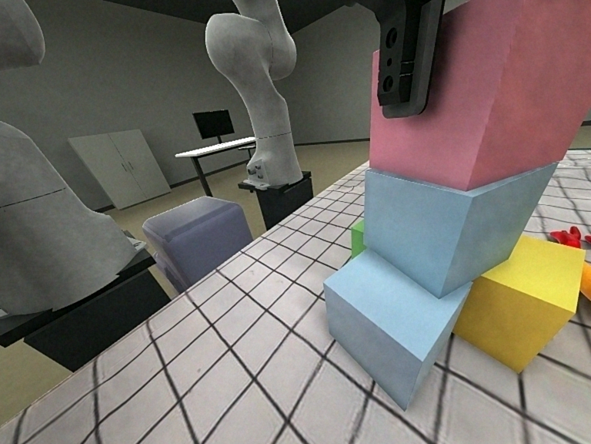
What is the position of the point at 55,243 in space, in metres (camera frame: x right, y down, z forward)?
(-0.317, 0.028, 0.242)

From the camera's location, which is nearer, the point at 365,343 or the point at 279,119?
the point at 365,343

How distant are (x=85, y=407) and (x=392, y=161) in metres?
0.316

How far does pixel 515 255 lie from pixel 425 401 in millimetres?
123

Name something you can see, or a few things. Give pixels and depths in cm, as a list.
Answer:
- blue cube (426, 221): 10.6 cm
- yellow cube (506, 331): 12.6 cm

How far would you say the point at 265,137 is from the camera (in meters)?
0.522

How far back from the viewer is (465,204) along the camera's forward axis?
0.281 ft

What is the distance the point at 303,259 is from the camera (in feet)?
0.898

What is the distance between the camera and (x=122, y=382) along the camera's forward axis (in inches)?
6.62

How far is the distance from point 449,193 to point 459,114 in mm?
35

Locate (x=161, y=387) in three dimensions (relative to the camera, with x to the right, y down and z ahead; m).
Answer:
(-0.117, 0.144, 0.159)

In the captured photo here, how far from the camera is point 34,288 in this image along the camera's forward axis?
238 mm

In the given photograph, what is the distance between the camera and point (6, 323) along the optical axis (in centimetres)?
23.6

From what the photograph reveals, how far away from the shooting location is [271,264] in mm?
276

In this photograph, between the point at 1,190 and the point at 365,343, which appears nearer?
the point at 365,343

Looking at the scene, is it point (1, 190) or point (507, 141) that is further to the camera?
point (1, 190)

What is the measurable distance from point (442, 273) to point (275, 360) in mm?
151

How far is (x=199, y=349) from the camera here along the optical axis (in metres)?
0.182
